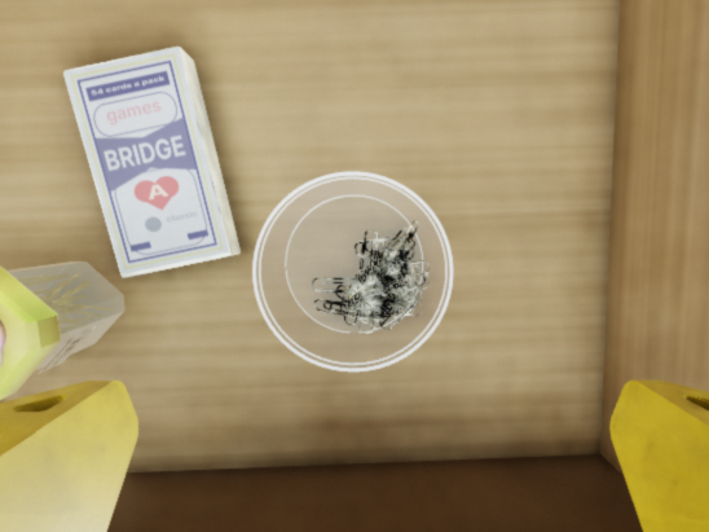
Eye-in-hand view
The depth of the spot at pixel (233, 17) is 24 centimeters.
From the lens, the spot at pixel (283, 359) is about 26 centimeters away.
A straight line from the spot at pixel (233, 17) to the spot at pixel (418, 395) would be 21 centimeters long.
The range from the camera to the spot at pixel (360, 126) is 25 centimeters.
Between the spot at pixel (612, 143) and the spot at pixel (360, 126), the distance is 13 centimeters.
From where the picture was taken, the spot at pixel (224, 86) is about 25 centimeters away.
The camera depth at the spot at pixel (339, 111) is 25 centimeters.
